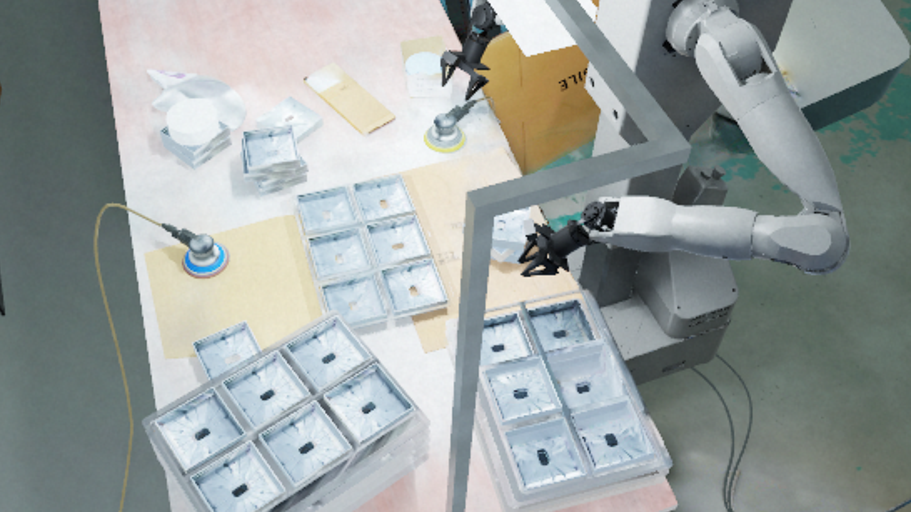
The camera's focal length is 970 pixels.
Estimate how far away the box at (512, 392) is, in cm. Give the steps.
Physical size ≈ 14.3 cm
Edges: (490, 398), (552, 383)
Size in pixels = √((552 - 490)² + (398 - 383)²) = 64 px
Distance from the camera = focal length · physical size / size in pixels = 970 · 14.3 / 64 = 216.7 cm
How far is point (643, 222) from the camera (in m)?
1.974
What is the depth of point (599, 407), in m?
2.021
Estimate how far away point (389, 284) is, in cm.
233.5
